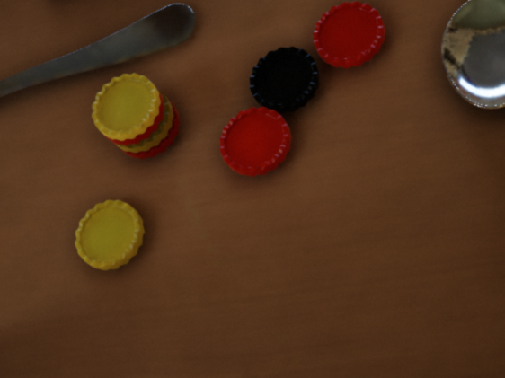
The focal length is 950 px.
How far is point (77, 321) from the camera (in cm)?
41.9
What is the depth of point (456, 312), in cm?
36.2
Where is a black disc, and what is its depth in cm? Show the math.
Location: (297, 77)
Edges: (253, 95), (317, 64)
Size in pixels = sqrt((317 - 253)**2 + (95 - 64)**2) = 71 px
Real size ~ 3.2 cm
Depth = focal length * real size / size in pixels = 950 * 3.2 / 71 = 42.8 cm
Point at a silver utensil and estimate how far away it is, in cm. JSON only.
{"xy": [168, 30], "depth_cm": 46.8}
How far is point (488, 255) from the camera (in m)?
0.37
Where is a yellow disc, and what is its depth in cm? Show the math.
Location: (96, 241)
Edges: (84, 260), (134, 210)
Size in pixels = sqrt((134 - 84)**2 + (260 - 210)**2) = 71 px
Real size ~ 3.2 cm
Depth = focal length * real size / size in pixels = 950 * 3.2 / 71 = 42.8 cm
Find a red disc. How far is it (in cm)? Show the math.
Location: (261, 145)
Edges: (226, 162), (284, 121)
Size in pixels = sqrt((284 - 226)**2 + (162 - 121)**2) = 71 px
Real size ~ 3.2 cm
Depth = focal length * real size / size in pixels = 950 * 3.2 / 71 = 42.8 cm
